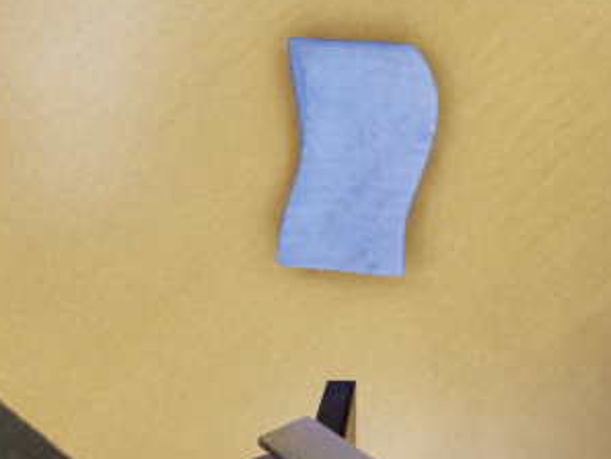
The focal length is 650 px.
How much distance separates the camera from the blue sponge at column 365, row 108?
0.295 m
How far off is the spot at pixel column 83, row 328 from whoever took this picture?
0.358 m
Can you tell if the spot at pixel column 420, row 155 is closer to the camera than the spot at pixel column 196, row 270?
yes
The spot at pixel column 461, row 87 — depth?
0.301 m
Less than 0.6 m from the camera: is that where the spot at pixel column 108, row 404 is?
yes
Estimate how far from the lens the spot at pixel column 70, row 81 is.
0.330 m
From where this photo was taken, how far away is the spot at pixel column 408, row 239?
0.322 m
